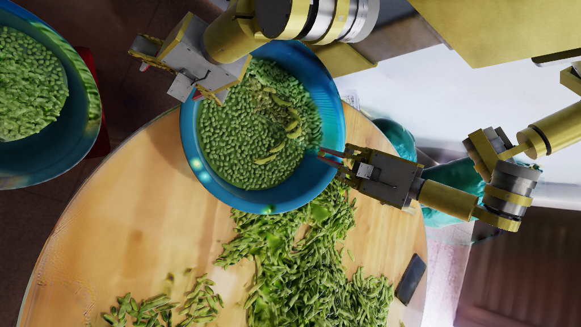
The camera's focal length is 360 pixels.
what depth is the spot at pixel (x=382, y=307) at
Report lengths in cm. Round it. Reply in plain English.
The spot at pixel (x=382, y=307) is at a depth of 111 centimetres.
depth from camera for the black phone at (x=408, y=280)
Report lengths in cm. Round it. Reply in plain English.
The estimated depth of the black phone at (x=408, y=280) from the camera is 121 centimetres.
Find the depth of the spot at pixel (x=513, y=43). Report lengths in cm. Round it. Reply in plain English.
From the look of it, the spot at pixel (x=513, y=43) is 72 centimetres from the camera.
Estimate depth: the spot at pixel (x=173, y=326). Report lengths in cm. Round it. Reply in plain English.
The spot at pixel (x=173, y=326) is at a depth of 78 centimetres.
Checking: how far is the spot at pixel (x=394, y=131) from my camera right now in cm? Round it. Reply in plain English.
The image puts the spot at pixel (x=394, y=131) at a depth of 199 centimetres.
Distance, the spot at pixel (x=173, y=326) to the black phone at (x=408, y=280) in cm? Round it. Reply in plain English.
Taking depth into account, the spot at pixel (x=173, y=326) and the black phone at (x=408, y=280) are 78 centimetres apart.
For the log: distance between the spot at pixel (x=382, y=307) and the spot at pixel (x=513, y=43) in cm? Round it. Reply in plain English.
The spot at pixel (x=382, y=307) and the spot at pixel (x=513, y=43) are 81 centimetres apart.
